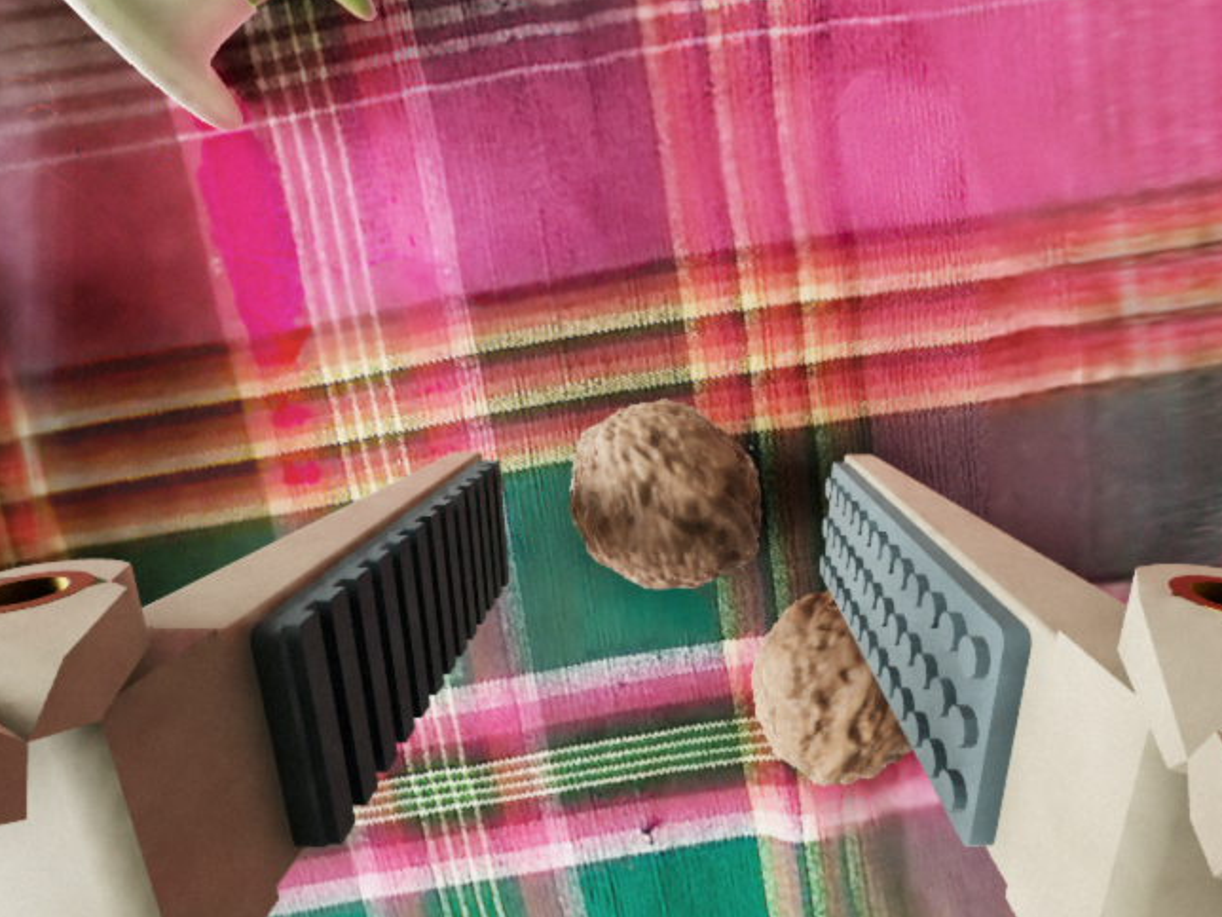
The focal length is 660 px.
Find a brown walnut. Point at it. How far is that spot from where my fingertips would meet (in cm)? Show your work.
Where the fingertips would meet: at (663, 516), depth ≈ 10.1 cm
Brown walnut: at (634, 519), depth ≈ 9.4 cm
Forward = object depth - fingertip depth = 9.4 - 10.1 = -0.7 cm
Right of the fingertips ≈ -0.4 cm
Down from the fingertips ≈ 0.0 cm
Straight-line distance = sqrt(forward^2 + right^2 + down^2) = sqrt((-0.7)^2 + (-0.4)^2 + 0.0^2) = 0.8 cm
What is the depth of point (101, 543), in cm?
12.1
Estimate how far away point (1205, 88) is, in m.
0.112
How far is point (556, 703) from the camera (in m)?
0.127
